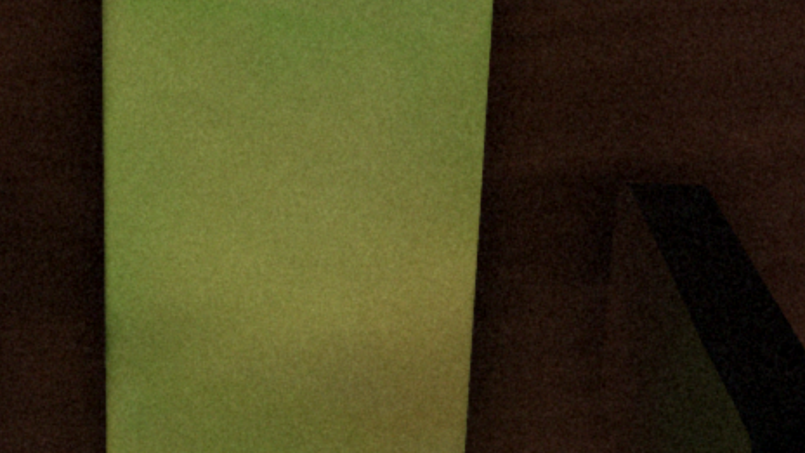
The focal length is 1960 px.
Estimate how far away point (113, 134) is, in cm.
14.8
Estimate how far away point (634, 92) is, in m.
0.164
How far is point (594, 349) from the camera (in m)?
0.172
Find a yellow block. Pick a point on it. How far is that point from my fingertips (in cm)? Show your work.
Where the fingertips would meet: pixel (281, 263), depth ≈ 16.6 cm
Yellow block: pixel (269, 394), depth ≈ 15.6 cm
Forward = object depth − fingertip depth = 15.6 − 16.6 = -1.0 cm
Right of the fingertips ≈ -0.2 cm
Down from the fingertips ≈ 0.9 cm
Total distance = √(forward² + right² + down²) = √((-1.0)² + (-0.2)² + 0.9²) = 1.4 cm
